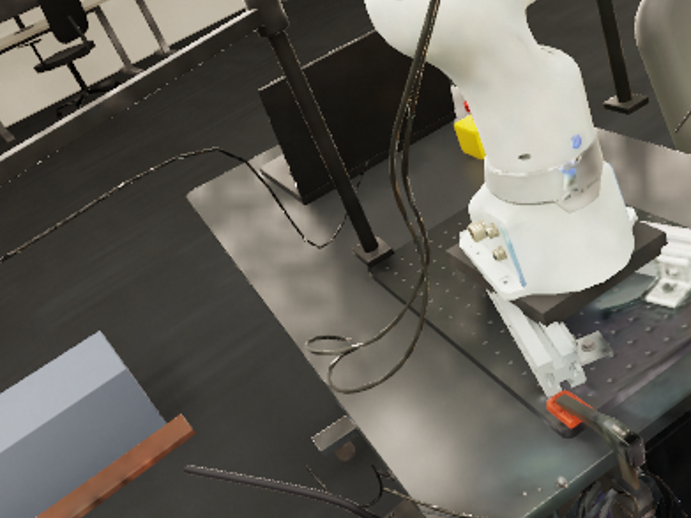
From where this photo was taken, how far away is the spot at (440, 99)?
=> around 139.4 cm
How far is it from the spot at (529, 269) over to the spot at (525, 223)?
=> around 5.3 cm
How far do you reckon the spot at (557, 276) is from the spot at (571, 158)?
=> around 12.9 cm
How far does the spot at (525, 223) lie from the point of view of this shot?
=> around 73.9 cm
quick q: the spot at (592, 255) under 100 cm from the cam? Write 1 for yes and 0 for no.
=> 1
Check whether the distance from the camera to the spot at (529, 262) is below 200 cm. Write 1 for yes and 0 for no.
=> 1
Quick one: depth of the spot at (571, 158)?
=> around 69.7 cm
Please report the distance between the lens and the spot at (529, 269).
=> around 76.3 cm
